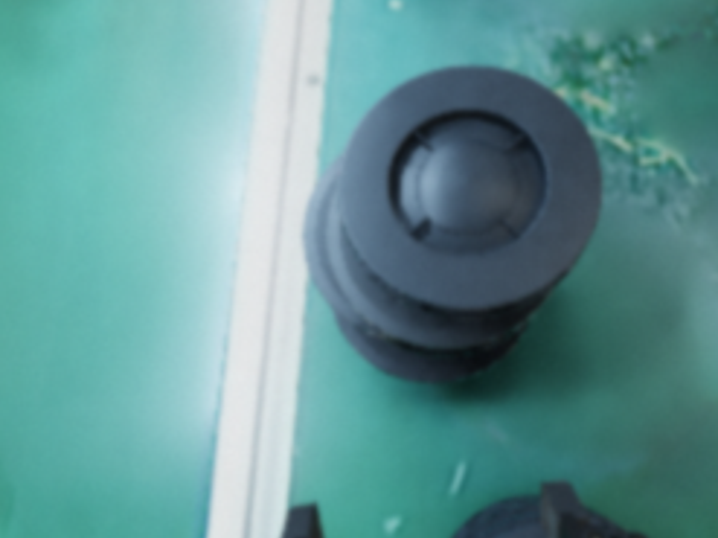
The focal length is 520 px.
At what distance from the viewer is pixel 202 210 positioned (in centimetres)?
36.1

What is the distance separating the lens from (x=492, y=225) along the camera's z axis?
21.8 centimetres

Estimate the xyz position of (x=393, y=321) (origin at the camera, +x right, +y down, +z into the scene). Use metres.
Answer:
(0.019, 0.025, 0.234)

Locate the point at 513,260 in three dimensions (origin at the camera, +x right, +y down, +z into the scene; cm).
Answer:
(6.5, -0.2, 20.7)

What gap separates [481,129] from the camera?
235mm

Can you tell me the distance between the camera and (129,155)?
1.256ft

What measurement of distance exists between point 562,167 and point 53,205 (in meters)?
0.332

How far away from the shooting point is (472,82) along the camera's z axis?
23.5 centimetres

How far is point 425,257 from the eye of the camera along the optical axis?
0.214m

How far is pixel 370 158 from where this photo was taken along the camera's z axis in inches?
9.13

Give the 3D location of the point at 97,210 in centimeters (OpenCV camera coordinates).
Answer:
(-17.0, -3.5, 37.4)

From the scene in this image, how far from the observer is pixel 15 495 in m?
0.324

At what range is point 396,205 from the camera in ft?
0.756

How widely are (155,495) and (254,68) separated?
0.287 m
